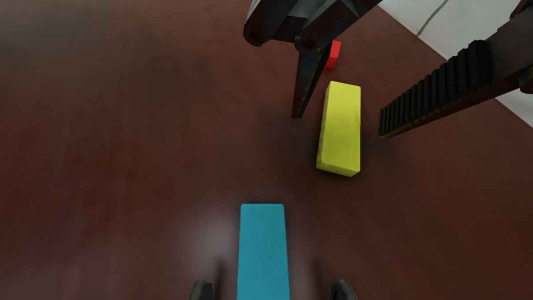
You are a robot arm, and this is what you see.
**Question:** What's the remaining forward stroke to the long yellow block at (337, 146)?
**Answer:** 64 mm.

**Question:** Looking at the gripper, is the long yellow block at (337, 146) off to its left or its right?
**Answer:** Right.

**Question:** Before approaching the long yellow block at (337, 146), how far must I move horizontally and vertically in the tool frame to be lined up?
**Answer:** 56 mm to the right / 56 mm up.

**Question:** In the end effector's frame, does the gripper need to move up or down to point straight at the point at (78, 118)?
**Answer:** Up.

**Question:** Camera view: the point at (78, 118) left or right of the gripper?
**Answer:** Left.

